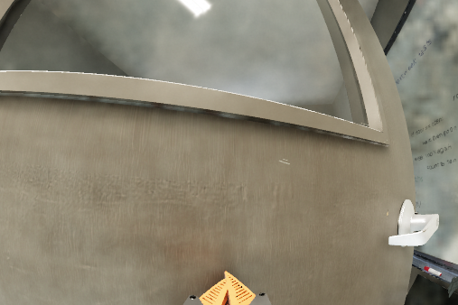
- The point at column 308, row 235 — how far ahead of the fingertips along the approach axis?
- Approximately 4.3 centimeters.
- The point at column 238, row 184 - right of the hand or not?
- yep
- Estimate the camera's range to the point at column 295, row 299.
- Around 15.7 centimeters.
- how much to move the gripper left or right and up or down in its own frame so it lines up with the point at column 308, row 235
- The gripper should go 8.1 centimeters to the right and 2.6 centimeters up.
